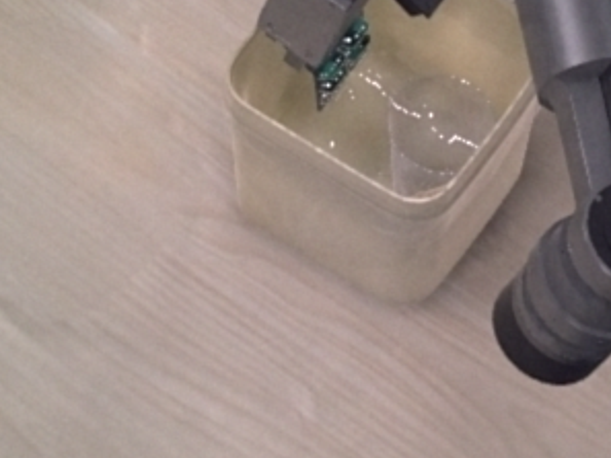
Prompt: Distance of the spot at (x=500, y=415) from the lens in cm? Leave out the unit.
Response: 223

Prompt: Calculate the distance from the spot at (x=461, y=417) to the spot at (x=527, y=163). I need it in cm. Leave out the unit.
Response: 18

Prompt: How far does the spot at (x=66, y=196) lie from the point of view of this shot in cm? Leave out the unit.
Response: 229

